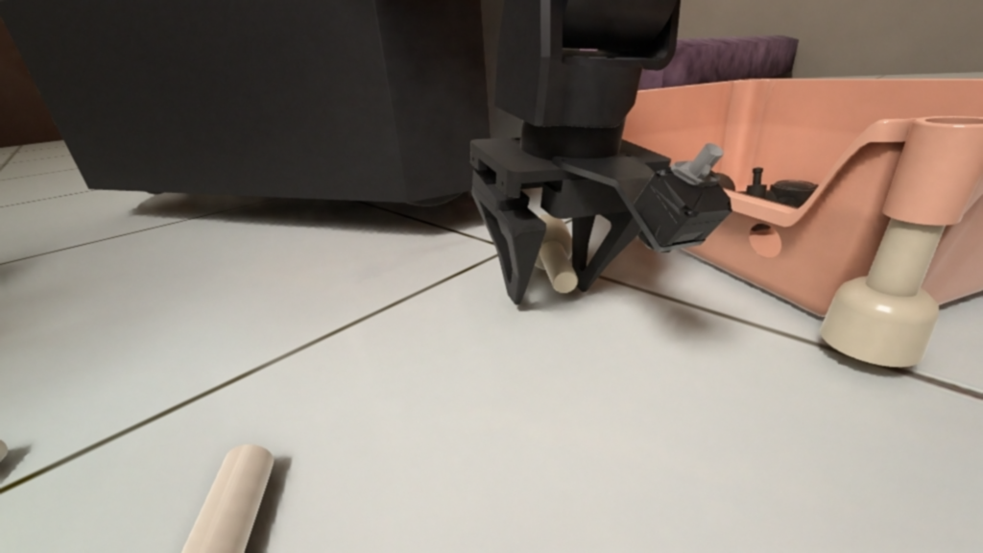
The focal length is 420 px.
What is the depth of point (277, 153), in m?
0.411
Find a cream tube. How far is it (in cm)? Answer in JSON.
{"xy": [222, 520], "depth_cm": 14.6}
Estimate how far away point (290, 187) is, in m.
0.426
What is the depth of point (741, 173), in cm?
47.3
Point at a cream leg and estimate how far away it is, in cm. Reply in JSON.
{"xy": [875, 317], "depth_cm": 19.6}
